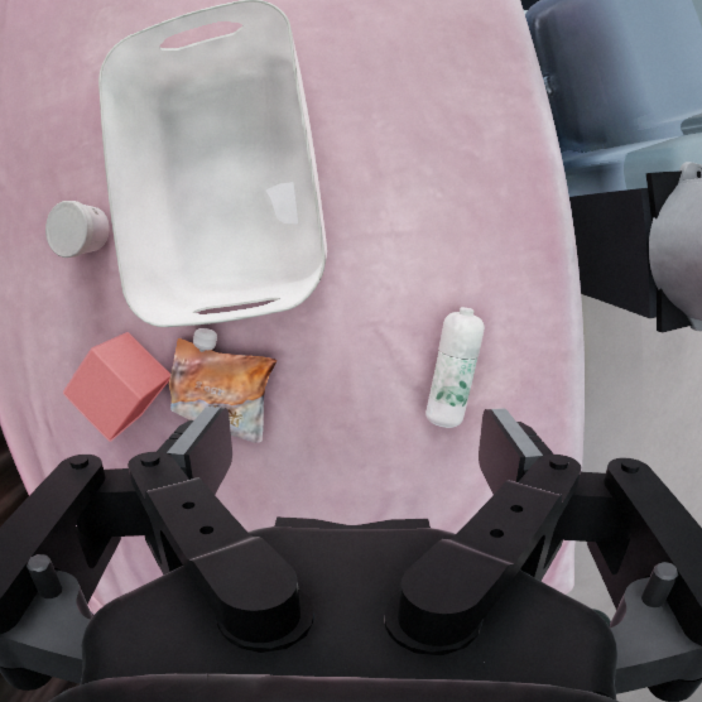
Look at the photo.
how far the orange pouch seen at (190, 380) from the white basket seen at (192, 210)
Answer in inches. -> That's roughly 6.5 in.
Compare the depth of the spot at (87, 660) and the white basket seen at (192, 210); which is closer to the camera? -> The spot at (87, 660), by the look of it.
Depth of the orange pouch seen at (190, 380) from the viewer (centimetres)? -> The camera is 41.6 cm from the orange pouch seen at (190, 380).
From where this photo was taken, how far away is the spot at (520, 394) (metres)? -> Looks like 0.433 m.
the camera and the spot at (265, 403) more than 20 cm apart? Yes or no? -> Yes.
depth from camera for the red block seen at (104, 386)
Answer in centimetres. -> The red block seen at (104, 386) sits about 37.5 cm away.
